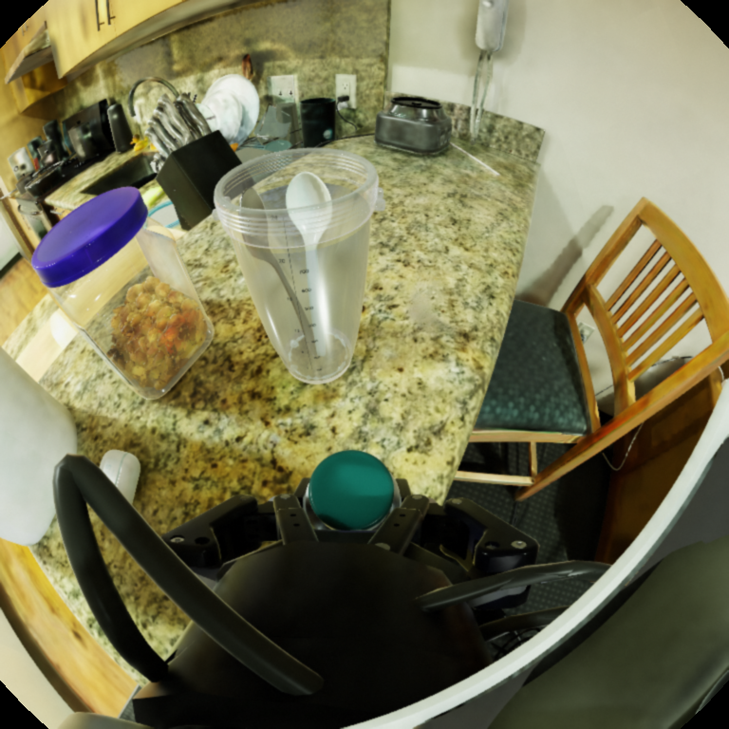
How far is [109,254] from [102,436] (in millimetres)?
195

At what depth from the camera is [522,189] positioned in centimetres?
58.1

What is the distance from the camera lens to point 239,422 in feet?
0.930

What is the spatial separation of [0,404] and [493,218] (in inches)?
26.63

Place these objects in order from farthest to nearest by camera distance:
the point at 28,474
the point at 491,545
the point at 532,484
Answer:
1. the point at 532,484
2. the point at 28,474
3. the point at 491,545

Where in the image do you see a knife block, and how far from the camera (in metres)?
(190, 155), 0.478 metres

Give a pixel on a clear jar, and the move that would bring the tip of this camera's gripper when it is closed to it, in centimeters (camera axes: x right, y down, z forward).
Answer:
[144,340], offset (-18.1, -10.0, 4.4)

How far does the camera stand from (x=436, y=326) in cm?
35.2

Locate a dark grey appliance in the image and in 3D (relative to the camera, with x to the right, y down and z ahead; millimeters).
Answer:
(425,134), at (134, -504, 599)

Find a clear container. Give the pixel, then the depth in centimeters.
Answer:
(326,255), 17.6 centimeters

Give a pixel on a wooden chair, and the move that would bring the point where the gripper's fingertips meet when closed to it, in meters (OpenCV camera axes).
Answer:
(534, 349), offset (0.426, -0.115, 0.549)

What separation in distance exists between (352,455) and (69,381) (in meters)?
0.389

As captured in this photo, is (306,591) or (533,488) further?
(533,488)

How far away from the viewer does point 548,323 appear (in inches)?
31.88

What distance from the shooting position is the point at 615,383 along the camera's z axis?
2.116 ft

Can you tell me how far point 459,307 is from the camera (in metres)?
0.370

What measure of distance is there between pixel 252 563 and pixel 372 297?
33.6cm

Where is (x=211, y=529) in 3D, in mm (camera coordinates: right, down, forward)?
(-60, 64, 109)

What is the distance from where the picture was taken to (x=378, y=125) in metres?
0.633

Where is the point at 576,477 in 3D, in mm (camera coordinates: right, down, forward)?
(924, 494, 1185)

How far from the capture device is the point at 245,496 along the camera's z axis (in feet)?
0.471

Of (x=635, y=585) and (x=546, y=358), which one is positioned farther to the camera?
(x=546, y=358)
